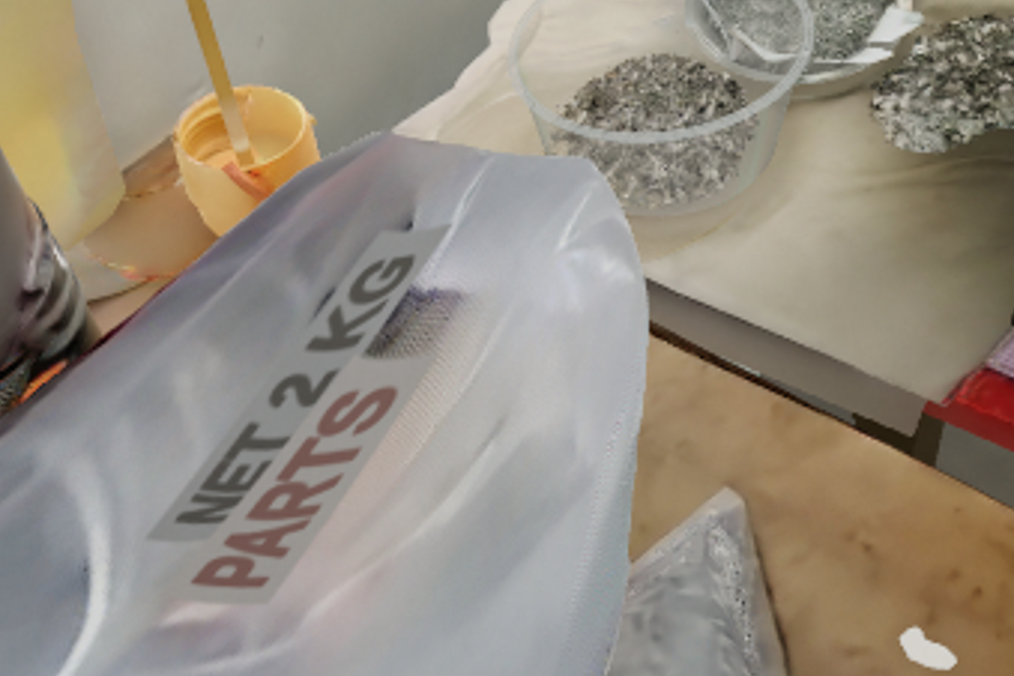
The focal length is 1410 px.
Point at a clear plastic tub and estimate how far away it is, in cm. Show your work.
Pixel: (701, 1)
Endpoints: (512, 83), (792, 83)
Size in pixels = 792 − 512 = 280 px
Actual size ≈ 13.6 cm
Distance from the camera = focal length × actual size ÷ size in pixels = 1410 × 13.6 ÷ 280 = 68.5 cm
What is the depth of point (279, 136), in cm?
71.7
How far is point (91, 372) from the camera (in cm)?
54.7
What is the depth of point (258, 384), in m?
0.536
